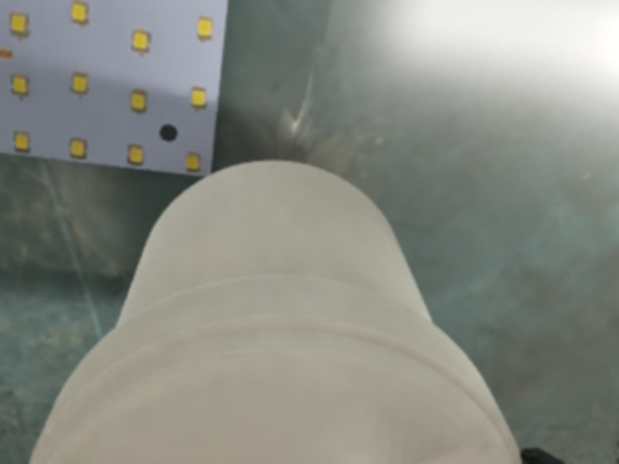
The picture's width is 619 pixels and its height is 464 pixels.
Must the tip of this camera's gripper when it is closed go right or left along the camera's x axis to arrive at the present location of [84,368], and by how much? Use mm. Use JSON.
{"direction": "left", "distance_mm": 22}

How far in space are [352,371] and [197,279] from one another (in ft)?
0.10

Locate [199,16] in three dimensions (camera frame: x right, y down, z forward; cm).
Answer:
(-2.4, -4.7, 15.3)

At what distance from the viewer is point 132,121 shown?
16.2 centimetres

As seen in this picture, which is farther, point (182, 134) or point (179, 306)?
point (182, 134)

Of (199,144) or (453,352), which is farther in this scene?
(199,144)

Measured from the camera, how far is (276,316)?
76 millimetres

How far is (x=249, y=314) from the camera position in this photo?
76 mm

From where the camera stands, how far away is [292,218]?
0.362ft

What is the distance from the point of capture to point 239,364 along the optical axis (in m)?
0.07

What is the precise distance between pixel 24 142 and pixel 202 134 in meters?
0.04

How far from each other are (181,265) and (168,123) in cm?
6.8

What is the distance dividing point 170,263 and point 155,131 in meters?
0.07

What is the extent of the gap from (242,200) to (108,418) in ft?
0.17

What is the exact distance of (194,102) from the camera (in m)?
0.16

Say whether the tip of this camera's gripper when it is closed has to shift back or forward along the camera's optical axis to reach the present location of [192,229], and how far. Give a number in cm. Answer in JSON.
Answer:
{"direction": "forward", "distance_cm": 1.8}

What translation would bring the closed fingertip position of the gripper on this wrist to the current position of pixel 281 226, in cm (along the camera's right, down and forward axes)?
(0.0, -3.7, 1.2)

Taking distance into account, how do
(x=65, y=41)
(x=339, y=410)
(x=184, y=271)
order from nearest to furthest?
(x=339, y=410)
(x=184, y=271)
(x=65, y=41)

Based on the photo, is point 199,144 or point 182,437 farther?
point 199,144

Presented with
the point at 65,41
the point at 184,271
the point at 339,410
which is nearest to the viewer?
the point at 339,410

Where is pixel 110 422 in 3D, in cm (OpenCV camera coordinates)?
(-2.1, 2.0, 7.4)

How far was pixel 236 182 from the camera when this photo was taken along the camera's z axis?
0.13 metres

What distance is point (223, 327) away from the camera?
76 mm

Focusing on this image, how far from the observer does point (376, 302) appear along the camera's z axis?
8.4 centimetres

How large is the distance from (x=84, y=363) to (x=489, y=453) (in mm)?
48

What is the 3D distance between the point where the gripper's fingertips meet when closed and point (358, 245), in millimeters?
39

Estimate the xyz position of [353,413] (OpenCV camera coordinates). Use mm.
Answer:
(5, 19, 76)
